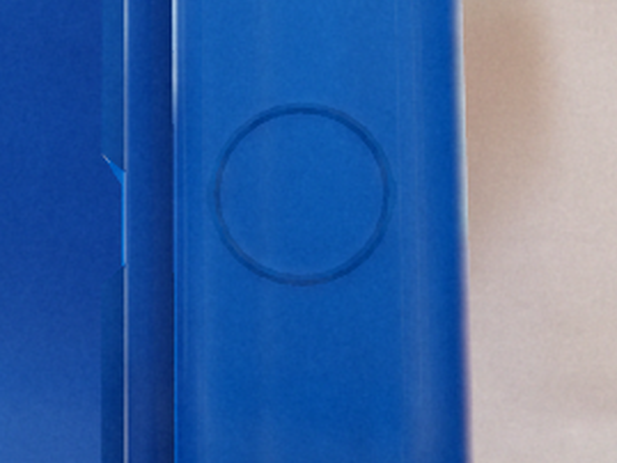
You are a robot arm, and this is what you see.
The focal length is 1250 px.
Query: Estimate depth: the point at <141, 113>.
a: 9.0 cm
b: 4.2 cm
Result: a
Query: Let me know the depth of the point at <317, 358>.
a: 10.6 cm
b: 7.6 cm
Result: b
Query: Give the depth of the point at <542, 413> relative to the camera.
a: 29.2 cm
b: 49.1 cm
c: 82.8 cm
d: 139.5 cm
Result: a
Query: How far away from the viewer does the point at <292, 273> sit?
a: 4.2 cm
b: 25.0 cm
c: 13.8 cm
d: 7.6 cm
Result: d
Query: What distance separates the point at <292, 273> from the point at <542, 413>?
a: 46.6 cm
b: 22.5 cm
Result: b
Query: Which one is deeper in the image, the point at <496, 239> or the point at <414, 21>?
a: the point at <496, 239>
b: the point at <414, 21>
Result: a
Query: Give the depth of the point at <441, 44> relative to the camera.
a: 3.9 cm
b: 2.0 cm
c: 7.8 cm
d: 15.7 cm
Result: c
